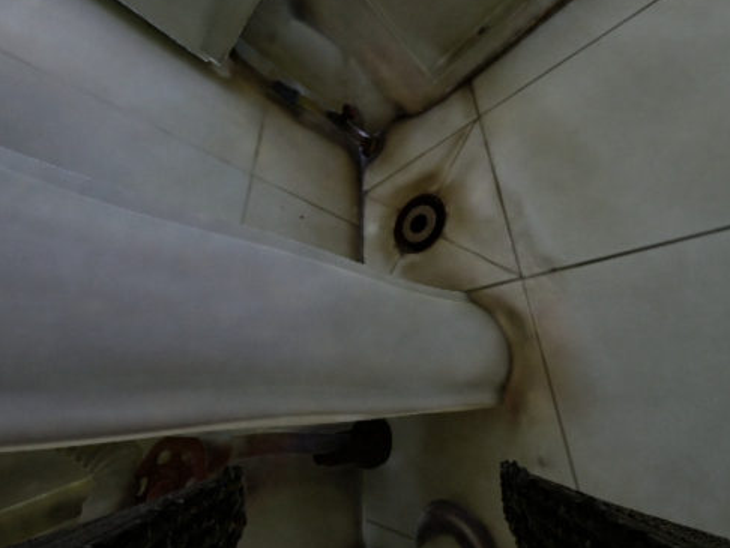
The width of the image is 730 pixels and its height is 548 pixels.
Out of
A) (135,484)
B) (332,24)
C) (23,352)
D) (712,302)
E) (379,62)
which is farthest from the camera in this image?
(379,62)

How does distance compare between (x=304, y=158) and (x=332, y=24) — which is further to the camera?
(x=304, y=158)

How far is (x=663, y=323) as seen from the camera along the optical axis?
0.859ft

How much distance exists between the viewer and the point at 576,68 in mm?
362

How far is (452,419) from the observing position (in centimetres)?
38.9

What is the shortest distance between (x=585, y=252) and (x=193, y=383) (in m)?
0.385

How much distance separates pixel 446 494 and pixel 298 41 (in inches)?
28.77

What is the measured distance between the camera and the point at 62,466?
265 mm

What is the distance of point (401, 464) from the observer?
0.430m

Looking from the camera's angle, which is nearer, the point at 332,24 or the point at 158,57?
the point at 158,57

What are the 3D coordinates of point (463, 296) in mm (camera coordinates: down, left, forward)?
(24, -138, 393)

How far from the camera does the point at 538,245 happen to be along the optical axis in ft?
1.160

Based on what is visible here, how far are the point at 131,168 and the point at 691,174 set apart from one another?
617 millimetres

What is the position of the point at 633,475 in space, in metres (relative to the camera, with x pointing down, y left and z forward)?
(0.173, -0.238, 0.261)

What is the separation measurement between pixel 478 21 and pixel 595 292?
1.578 feet

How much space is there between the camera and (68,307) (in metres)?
0.113

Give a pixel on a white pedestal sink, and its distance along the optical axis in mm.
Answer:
(72,280), 115 mm

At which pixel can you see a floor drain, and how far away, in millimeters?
(407,230), 536 millimeters

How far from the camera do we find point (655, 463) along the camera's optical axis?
25.2cm
